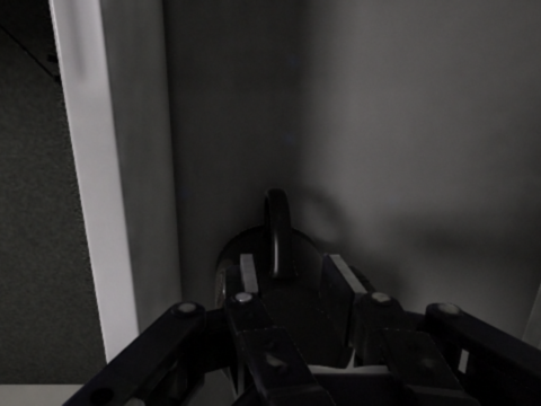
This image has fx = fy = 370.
> How far do you have to raise or lower the gripper, in its own frame, to point straight at the point at [393, 102]? (Unit: mm)
75 mm up in the wrist view.
> How far do you have to raise or lower the gripper, in its own frame, to point straight at the point at [247, 5]? (Unit: mm)
136 mm up in the wrist view.
> How far ahead along the tool axis is the point at [247, 5] from the TCP? (Unit: mm)
113 mm more.
> Determine the axial distance between the fingertips and the point at [402, 257]. (Unit: mm)
129 mm or so.
> how far sideways is the point at [393, 102] from the tool tip
(Unit: mm)
I'd say 91 mm to the right.
> lateral offset of the point at [247, 5] from the gripper fingers? (Unit: mm)
14 mm to the left, roughly.
> From the jaws, how far left or right is the point at [402, 257]? (Unit: mm)
My estimate is 118 mm to the right.
> How far forward until the jaws are level with the point at [393, 102]? (Unit: mm)
118 mm from the fingertips.
